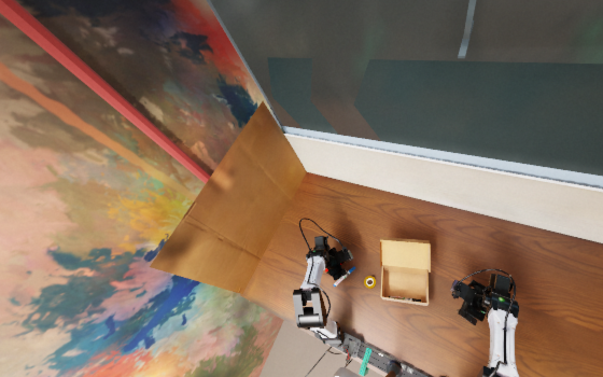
As far as I can tell, the cardboard box at (415, 260) is 1.144 m from the camera.
The distance between the lens and the point at (532, 339) is 0.985 m.
Along the camera's viewing axis, the point at (545, 204) is 0.996 m out.
In camera coordinates, the point at (158, 199) has a depth of 0.984 m.
The point at (213, 299) and the point at (573, 360) differ in depth, and the closer of them is the point at (573, 360).
The camera is separated from the point at (236, 273) by 1.402 m.
